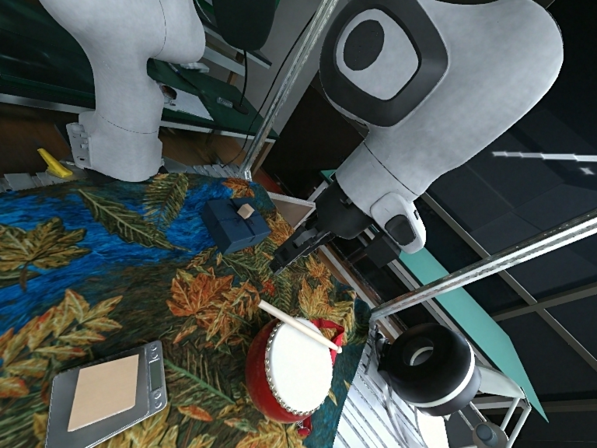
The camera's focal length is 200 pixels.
Does the red drum at 277,373 lie beyond 80 cm of the camera? Write 1 for yes and 0 for no.
Answer:
0
What's the camera depth reading for the wooden block at 100,401? (Unit: cm) Round it.
Answer:
That's 25 cm.
Given the wooden drum stick at 271,310 and the dark blue gift box at 204,218, return the one farther from the camera.
Answer:
It would be the dark blue gift box.
Is the spot at 226,191 less than 140 cm away from where the picture was taken? Write 1 for yes and 0 for no.
Answer:
1
Estimate the distance from the camera to the spot at 512,187. (Unit: cm) Round it.
Answer:
It's about 140 cm away.
between the spot at 256,284 and the spot at 534,191 which is further from camera
Answer:
Probably the spot at 534,191.
